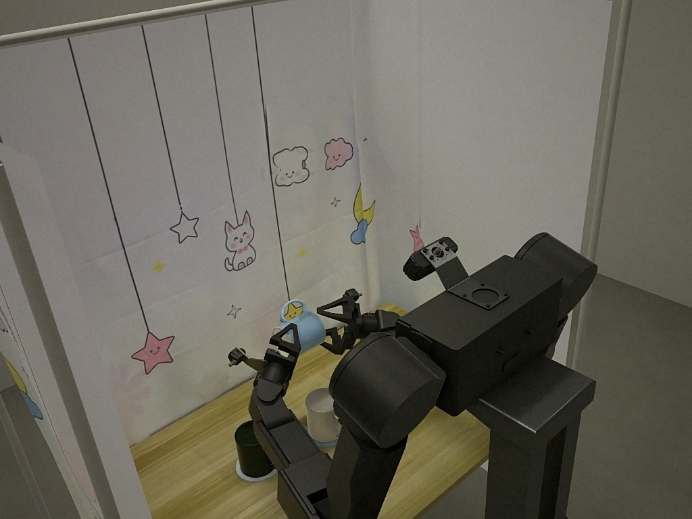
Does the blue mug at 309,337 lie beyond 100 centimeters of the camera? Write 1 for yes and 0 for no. 1
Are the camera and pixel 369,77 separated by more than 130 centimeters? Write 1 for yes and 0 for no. 1
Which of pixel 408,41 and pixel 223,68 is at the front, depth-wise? Pixel 223,68.
